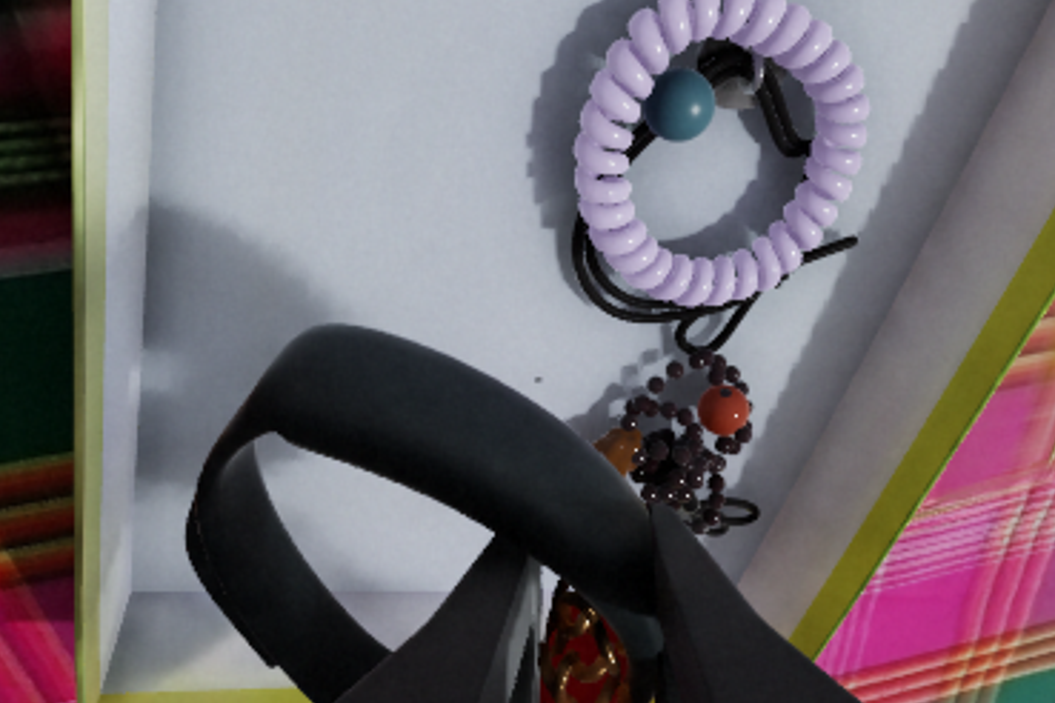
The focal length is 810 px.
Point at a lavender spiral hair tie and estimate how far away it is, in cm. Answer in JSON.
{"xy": [824, 61], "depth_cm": 13.2}
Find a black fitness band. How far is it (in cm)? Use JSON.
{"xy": [536, 464], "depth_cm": 9.1}
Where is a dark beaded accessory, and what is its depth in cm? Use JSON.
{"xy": [673, 487], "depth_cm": 17.0}
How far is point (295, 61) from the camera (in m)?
0.125
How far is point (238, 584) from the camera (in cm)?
9.8
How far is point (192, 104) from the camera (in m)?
0.124
